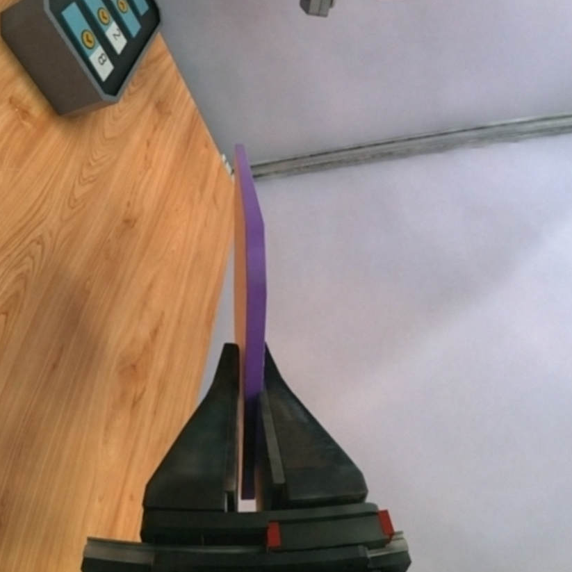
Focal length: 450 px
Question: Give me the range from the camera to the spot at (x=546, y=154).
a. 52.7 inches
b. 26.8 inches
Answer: b

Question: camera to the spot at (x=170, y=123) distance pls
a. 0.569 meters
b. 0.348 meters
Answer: a

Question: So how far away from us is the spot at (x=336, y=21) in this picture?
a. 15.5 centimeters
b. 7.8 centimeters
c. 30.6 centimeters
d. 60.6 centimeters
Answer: d

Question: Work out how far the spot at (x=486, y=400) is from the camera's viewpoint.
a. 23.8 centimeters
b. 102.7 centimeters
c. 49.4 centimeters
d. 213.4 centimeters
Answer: c

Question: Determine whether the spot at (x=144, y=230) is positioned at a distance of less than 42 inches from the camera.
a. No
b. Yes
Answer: b

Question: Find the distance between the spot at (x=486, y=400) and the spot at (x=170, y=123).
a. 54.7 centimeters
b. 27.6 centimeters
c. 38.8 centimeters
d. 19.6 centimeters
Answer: a

